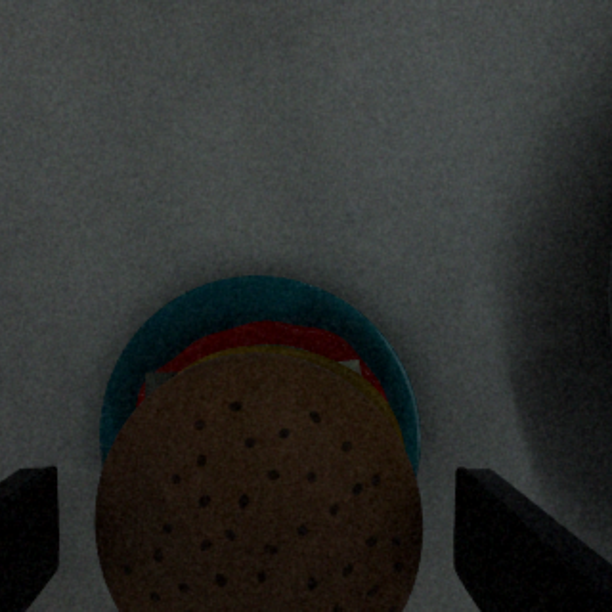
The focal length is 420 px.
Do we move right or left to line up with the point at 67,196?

From what I can see, left.

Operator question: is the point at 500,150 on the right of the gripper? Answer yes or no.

yes

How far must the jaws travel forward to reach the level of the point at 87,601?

44 millimetres forward.

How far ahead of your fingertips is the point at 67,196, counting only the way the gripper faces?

45 millimetres in the pointing direction.

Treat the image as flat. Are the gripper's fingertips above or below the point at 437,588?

In the image, the gripper's fingertips are above the point at 437,588.

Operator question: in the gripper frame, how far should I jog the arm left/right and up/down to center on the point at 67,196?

The gripper should go 65 millimetres left and 78 millimetres up.

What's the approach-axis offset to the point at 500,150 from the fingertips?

Around 45 millimetres to go.

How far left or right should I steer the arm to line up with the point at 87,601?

It's 59 millimetres left.

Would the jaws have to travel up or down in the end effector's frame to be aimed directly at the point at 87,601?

Shift down.

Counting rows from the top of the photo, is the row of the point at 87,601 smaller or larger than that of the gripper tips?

The row number is larger for the point at 87,601.

